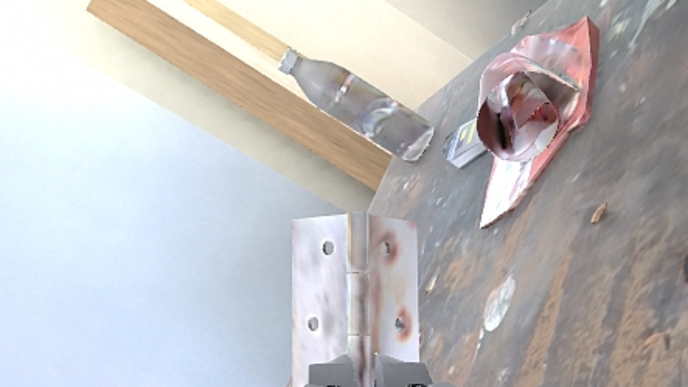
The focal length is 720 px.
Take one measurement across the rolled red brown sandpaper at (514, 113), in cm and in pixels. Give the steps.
Physical size ≈ 8.7 cm
Endpoints: (494, 155), (539, 64)
Apparent size = √((539 - 494)² + (155 - 64)²) = 102 px
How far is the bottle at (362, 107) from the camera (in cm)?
95.4
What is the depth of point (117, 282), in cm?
207.4
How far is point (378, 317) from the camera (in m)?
0.238
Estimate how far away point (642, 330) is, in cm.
39.8
